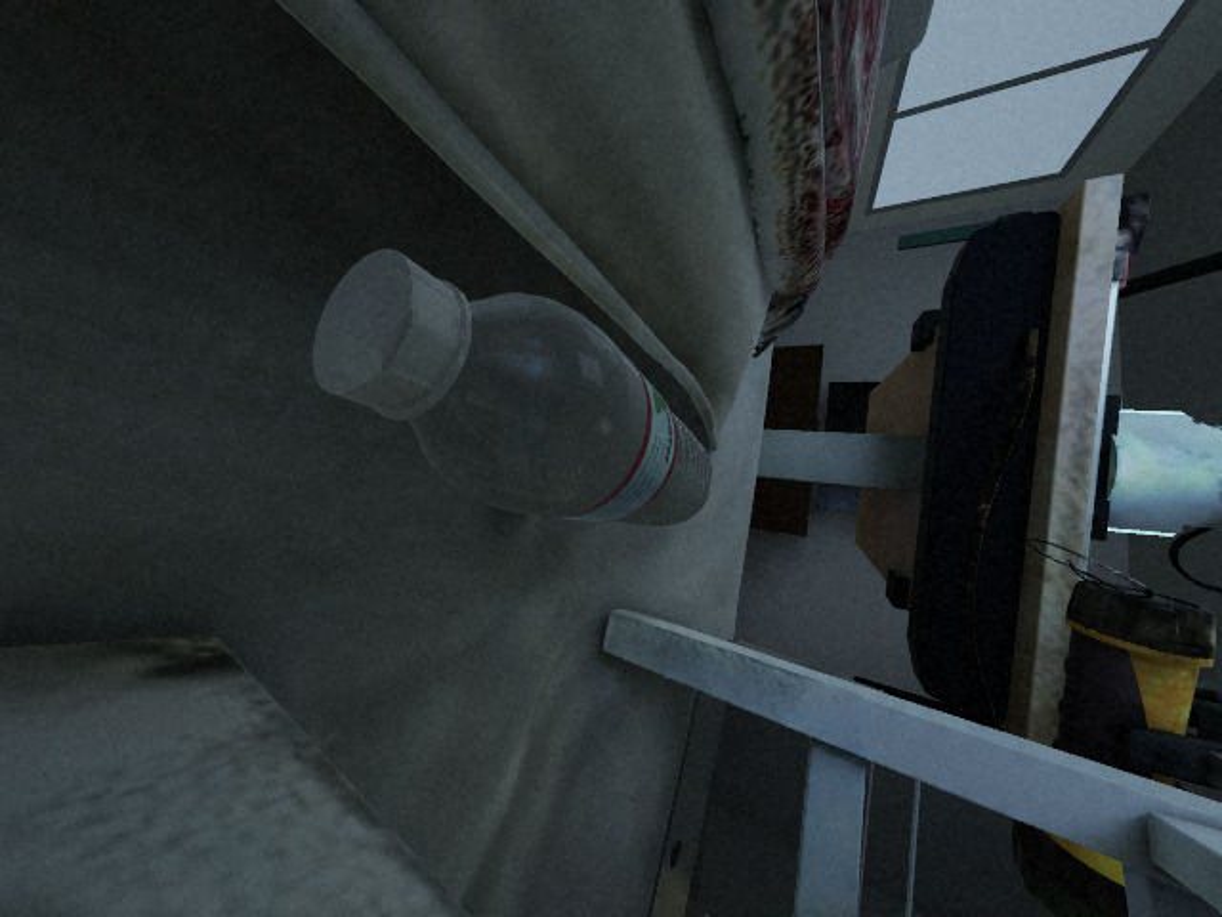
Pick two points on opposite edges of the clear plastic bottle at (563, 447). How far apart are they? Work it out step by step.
Physical span ~ 5.2 cm
Endpoints: (530, 513), (615, 346)
Span in the image = sqrt((615 - 530)**2 + (513 - 346)**2) = 187 px
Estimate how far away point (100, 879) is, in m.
0.03
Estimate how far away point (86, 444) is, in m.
0.06
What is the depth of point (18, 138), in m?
0.06
